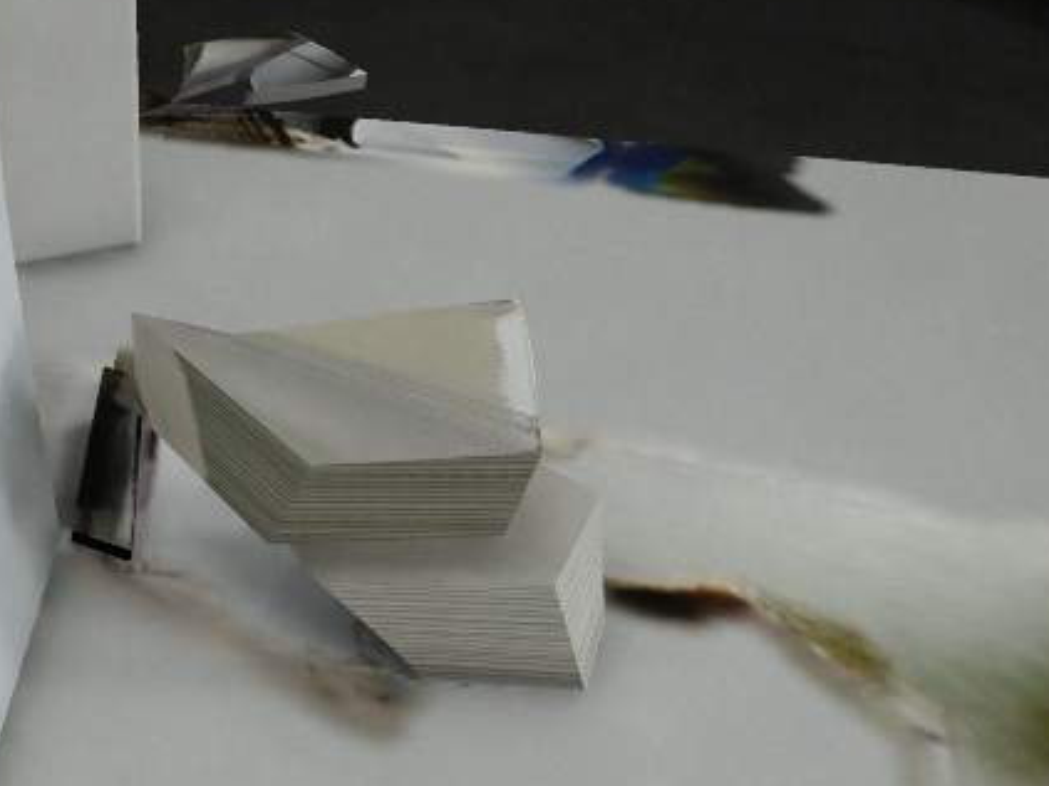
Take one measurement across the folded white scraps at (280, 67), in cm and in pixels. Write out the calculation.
Real size ≈ 7.0 cm
Edge pixels: (183, 76), (349, 62)
Size in the image = √((349 - 183)² + (76 - 62)²) = 167 px
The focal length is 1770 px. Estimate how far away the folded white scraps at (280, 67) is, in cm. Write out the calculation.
Distance = focal length · real size / size in the image = 1770 · 7.0 / 167 = 74.2 cm
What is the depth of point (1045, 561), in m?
0.53
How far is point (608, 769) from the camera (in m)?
0.44
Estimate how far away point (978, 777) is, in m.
0.45
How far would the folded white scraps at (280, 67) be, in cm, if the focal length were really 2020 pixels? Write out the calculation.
Distance = focal length · real size / size in the image = 2020 · 7.0 / 167 = 84.7 cm
